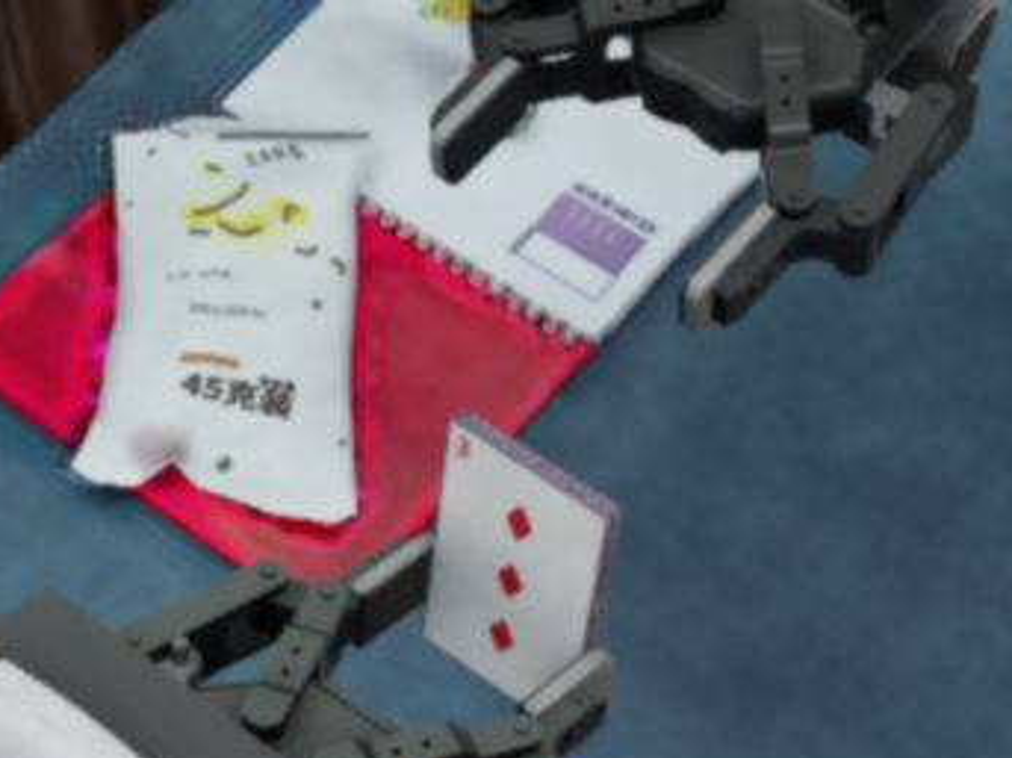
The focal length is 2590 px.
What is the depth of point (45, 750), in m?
0.60
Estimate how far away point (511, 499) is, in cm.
74.0
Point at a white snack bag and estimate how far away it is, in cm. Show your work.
Location: (196, 293)
Edges: (118, 304), (353, 328)
Span in the image = √((353 - 118)² + (328 - 304)²) = 236 px
Real span ≈ 10.1 cm
Distance = focal length · real span / span in the image = 2590 · 10.1 / 236 = 110.8 cm
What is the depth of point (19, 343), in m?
1.10
